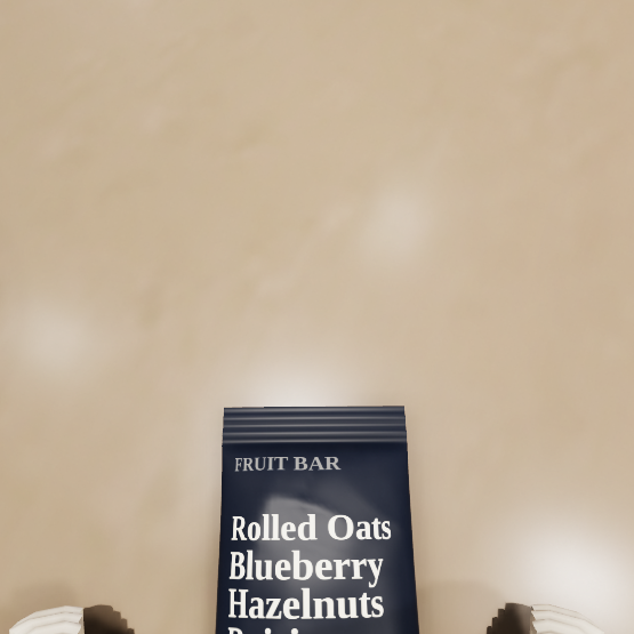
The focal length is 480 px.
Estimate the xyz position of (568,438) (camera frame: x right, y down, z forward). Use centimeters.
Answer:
(8.7, 4.2, 16.5)

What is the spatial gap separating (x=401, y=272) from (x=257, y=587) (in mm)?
121

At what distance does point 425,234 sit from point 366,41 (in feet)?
0.37

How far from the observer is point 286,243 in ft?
0.63

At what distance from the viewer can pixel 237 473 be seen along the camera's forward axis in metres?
0.15

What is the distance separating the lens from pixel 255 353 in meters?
0.17

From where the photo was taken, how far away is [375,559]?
5.37 inches

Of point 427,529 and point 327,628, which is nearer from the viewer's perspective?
point 327,628

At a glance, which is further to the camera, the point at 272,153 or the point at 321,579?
the point at 272,153

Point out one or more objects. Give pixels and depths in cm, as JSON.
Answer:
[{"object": "blueberry fruit bar", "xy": [348, 631], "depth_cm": 12.8}]

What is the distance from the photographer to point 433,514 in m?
0.15

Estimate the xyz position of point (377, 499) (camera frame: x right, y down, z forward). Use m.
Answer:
(0.018, 0.056, 0.144)

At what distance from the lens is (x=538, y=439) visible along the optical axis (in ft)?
0.54

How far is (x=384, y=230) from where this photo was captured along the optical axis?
0.645ft

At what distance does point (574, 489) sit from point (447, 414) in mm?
47

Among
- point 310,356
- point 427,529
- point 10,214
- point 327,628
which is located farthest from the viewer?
point 10,214

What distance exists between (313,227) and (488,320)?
0.08 metres

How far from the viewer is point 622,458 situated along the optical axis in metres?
0.16
